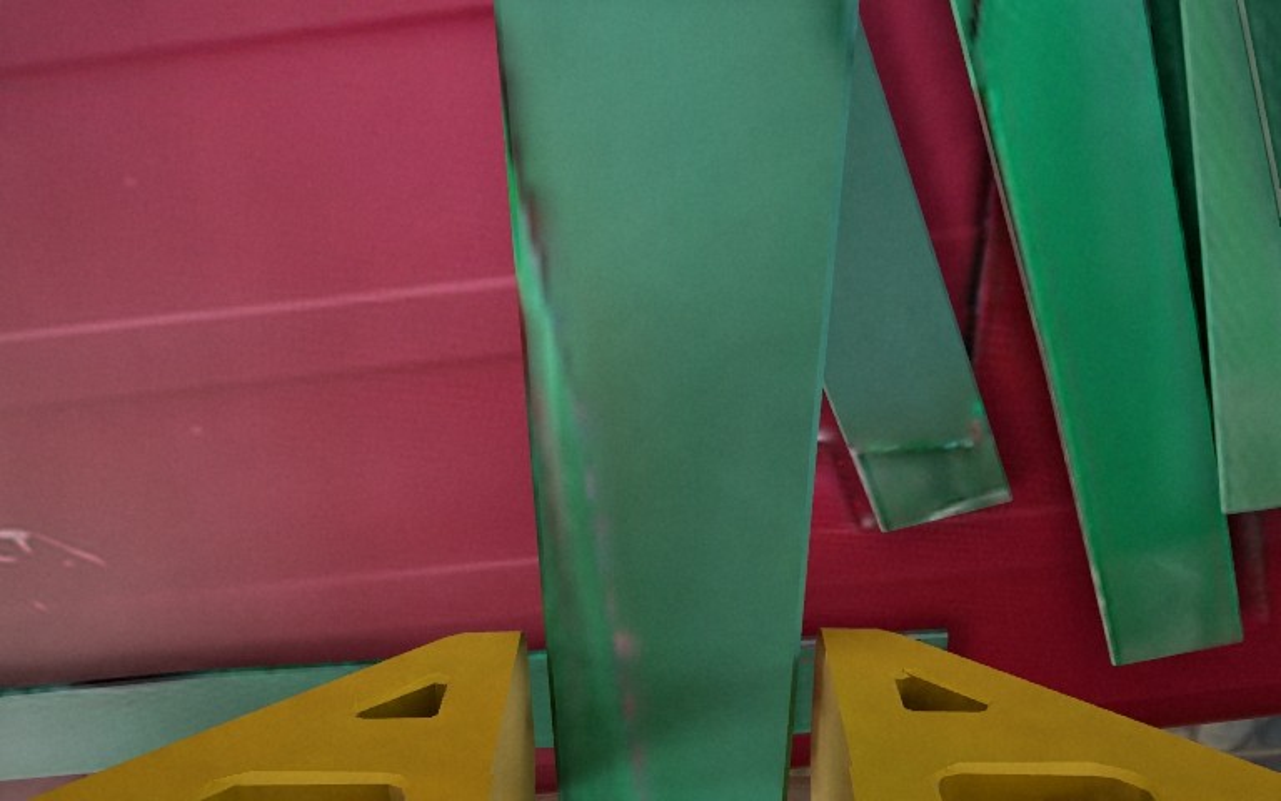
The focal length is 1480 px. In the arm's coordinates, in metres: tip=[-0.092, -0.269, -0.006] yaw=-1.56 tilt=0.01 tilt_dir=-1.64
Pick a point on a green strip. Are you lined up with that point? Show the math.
Green strip: at (1039, 100)
Where the gripper would land: (661, 209)
Gap right in the image ~ 0.036 m
Gap up in the image ~ 0.014 m
Image right, in the arm's axes = (cos(yaw), sin(yaw)) = (cos(-1.56), sin(-1.56)) = (0.011, -1.000)
Image up, in the arm's axes = (-sin(yaw), cos(yaw)) = (1.000, 0.011)
Move = gap right * image right + gap up * image up = 0.036 * (0.011, -1.000) + 0.014 * (1.000, 0.011) = (0.014, -0.036) m
Goal = tip + move = (-0.092, -0.269) + (0.014, -0.036) = (-0.078, -0.305) m
Distance to move = sqrt(0.014**2 + (-0.036)**2) = 0.039 m
Lined up (within 0.02 m)? 0.039 >= 0.02, so no
